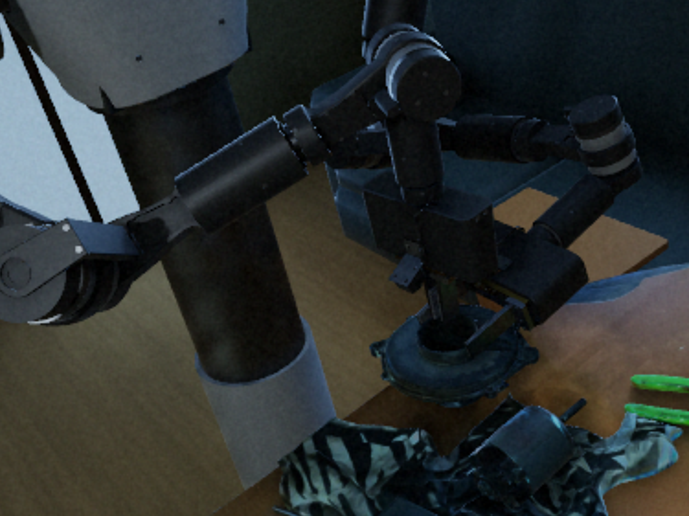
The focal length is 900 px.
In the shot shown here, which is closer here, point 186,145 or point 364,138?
point 186,145

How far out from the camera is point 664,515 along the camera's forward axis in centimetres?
84.0

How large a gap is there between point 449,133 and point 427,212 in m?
0.401

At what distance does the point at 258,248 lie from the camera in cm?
117.1

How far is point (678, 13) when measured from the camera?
2185 mm

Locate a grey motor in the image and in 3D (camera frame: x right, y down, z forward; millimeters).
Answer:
[517, 450], at (162, 182, 840)

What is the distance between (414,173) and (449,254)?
87 mm

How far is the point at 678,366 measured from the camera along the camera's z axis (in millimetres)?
999

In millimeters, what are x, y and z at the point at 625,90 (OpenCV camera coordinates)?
(752, -446, 2433)

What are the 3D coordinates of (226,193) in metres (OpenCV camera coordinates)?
(-0.100, -0.055, 0.765)

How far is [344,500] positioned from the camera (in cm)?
92.3

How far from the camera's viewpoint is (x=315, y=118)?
767 millimetres

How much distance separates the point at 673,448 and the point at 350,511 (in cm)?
32.9

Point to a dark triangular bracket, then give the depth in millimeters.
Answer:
[397,513], 868 millimeters

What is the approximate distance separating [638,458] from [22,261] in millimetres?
604

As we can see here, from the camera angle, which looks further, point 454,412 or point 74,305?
point 454,412

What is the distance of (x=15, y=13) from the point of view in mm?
942

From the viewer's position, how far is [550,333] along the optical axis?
1.092 m

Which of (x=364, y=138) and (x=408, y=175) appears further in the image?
(x=364, y=138)
